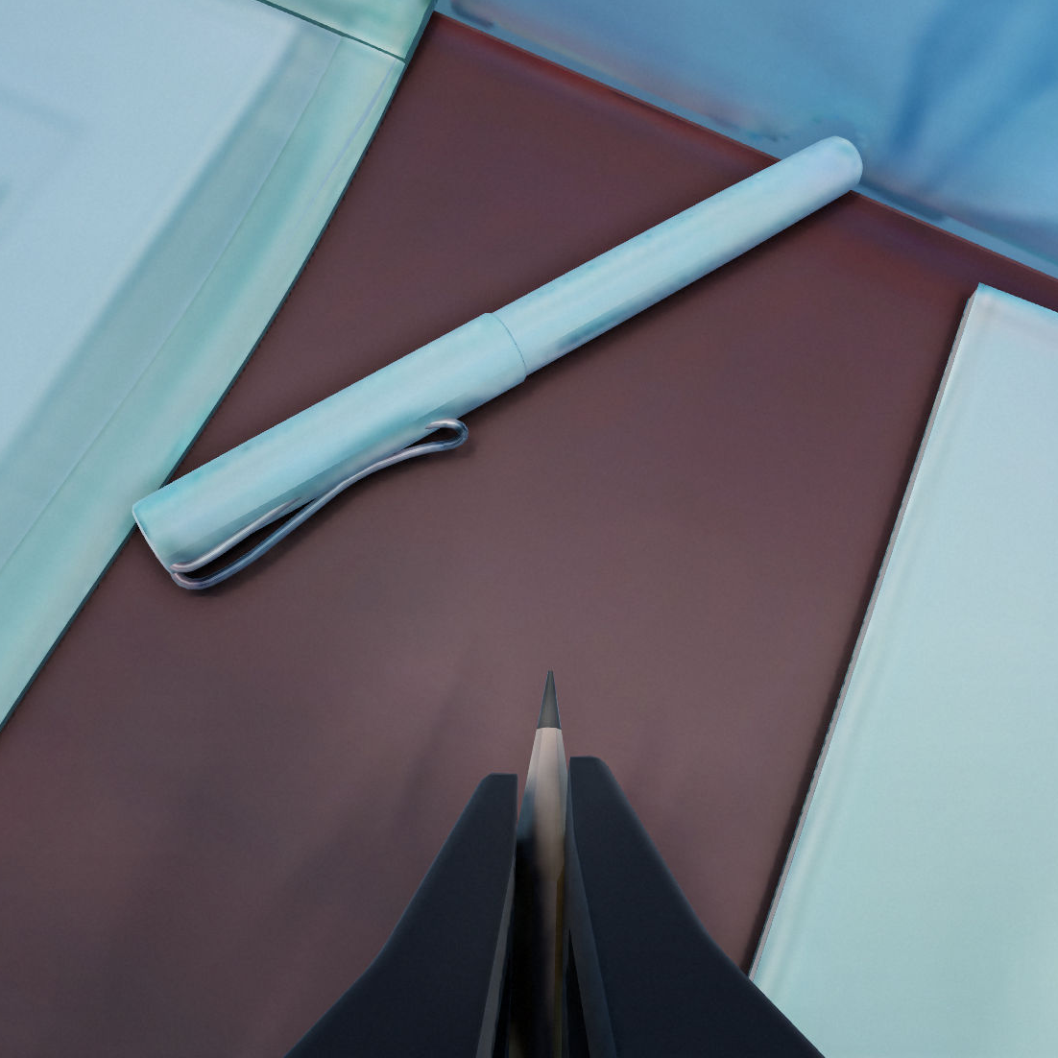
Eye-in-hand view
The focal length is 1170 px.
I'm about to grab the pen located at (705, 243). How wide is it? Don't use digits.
one centimetre

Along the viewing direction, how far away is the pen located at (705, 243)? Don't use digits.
twenty centimetres

